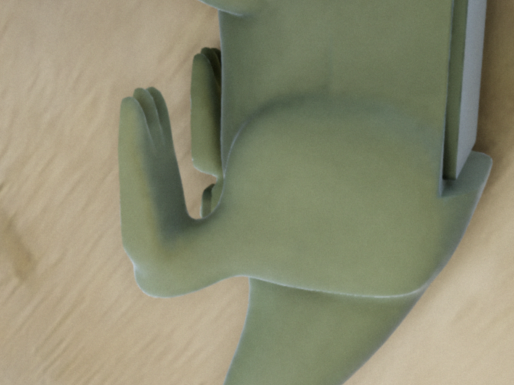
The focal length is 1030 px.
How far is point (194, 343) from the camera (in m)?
0.22
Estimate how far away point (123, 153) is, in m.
0.17
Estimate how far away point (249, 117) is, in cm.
16.6
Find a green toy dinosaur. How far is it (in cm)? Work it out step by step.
Pixel: (385, 79)
Edges: (119, 196), (481, 196)
Apparent size = 481 - 119 = 362 px
True size ≈ 5.7 cm
Depth = focal length * true size / apparent size = 1030 * 5.7 / 362 = 16.2 cm
